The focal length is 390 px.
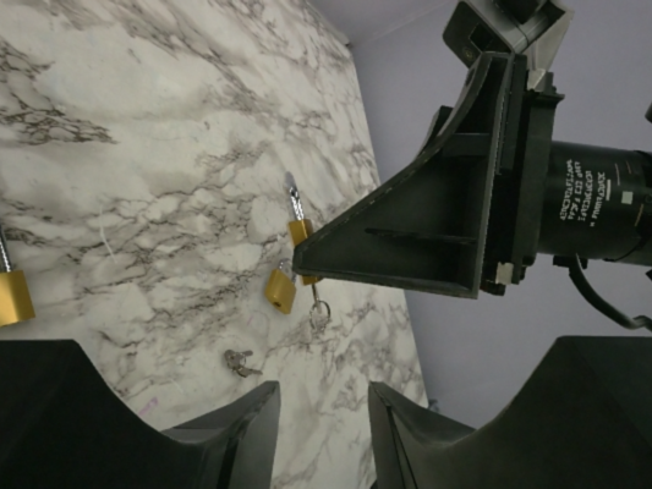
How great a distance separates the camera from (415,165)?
16.6 cm

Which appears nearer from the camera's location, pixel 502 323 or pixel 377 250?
pixel 377 250

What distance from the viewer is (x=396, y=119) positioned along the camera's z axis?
0.803 m

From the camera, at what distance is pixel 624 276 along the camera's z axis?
0.621 metres

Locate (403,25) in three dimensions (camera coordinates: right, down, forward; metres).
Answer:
(0.156, -0.443, 0.792)

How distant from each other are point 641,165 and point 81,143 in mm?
317

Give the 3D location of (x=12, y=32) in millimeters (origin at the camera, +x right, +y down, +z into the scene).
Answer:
(-188, -128, 240)

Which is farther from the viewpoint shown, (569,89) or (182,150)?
(569,89)

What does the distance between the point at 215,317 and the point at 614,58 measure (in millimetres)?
724

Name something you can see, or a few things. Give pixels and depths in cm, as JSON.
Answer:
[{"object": "keys", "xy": [237, 358], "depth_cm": 32.9}]

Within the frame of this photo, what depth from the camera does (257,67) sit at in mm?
474

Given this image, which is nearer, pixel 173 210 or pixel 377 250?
pixel 377 250

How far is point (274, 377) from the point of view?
0.374 m

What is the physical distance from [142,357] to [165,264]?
69 mm

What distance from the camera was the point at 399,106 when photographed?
800 mm

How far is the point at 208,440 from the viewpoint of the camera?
0.214ft

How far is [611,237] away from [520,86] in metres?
0.083

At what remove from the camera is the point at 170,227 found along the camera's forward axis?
30.9cm
